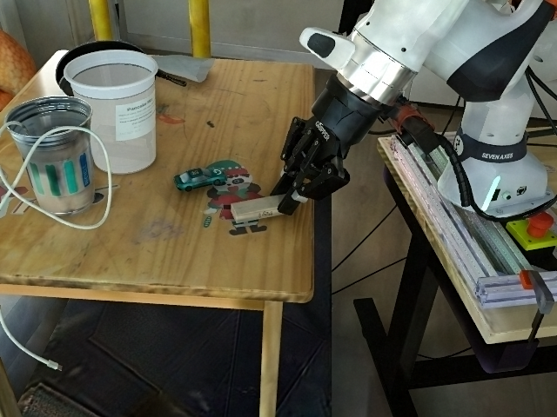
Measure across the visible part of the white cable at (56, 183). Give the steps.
Actual span ≈ 10.0 cm
Opposite edges: (56, 128), (56, 219)
Span in the image = 219 - 128 = 91 px
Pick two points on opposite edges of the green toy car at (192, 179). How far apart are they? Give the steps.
Actual span ≈ 7.0 cm
Opposite edges: (174, 183), (225, 172)
Span in the image = √((225 - 174)² + (183 - 172)²) = 52 px
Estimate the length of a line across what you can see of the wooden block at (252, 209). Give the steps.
Actual span ≈ 5.9 cm
Opposite edges: (232, 213), (278, 205)
Span in the image = √((278 - 232)² + (213 - 205)²) = 47 px
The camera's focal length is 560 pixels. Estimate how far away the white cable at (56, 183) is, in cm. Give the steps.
Depth = focal length × actual span / span in the image = 560 × 10.0 / 91 = 61.5 cm
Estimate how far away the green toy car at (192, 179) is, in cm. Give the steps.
Depth = focal length × actual span / span in the image = 560 × 7.0 / 52 = 75.4 cm
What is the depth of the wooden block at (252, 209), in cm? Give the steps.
Depth = focal length × actual span / span in the image = 560 × 5.9 / 47 = 70.3 cm
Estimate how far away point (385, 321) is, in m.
1.793
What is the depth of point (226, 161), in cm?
80.0
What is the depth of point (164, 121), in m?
0.883
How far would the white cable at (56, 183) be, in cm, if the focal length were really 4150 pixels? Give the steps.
Depth = focal length × actual span / span in the image = 4150 × 10.0 / 91 = 456.0 cm
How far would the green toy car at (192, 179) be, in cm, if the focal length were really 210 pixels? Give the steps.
Depth = focal length × actual span / span in the image = 210 × 7.0 / 52 = 28.3 cm
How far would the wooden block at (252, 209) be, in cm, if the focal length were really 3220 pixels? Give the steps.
Depth = focal length × actual span / span in the image = 3220 × 5.9 / 47 = 404.2 cm
